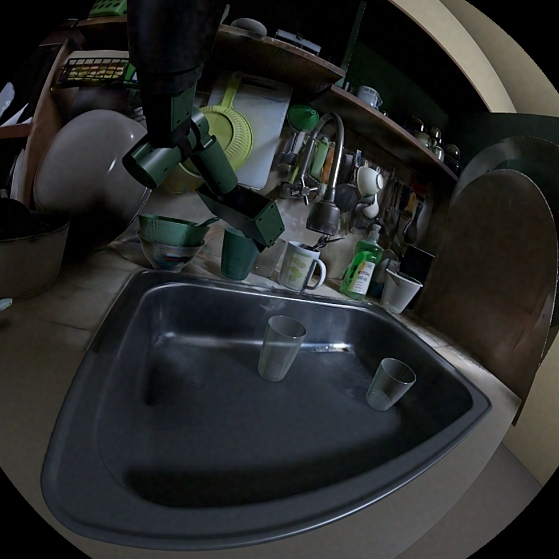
### Quick check: how far is the white cutting board at pixel (x=274, y=107) from the clear drinking glass at pixel (x=289, y=341)? (Unit: mm)
about 527 millimeters

### Work out how far the brown board at pixel (x=517, y=237) is from the camera's viewpoint. (Unit: mm)
about 359 millimeters

### Point (x=61, y=425) — depth? (Unit: mm)
about 94 millimeters

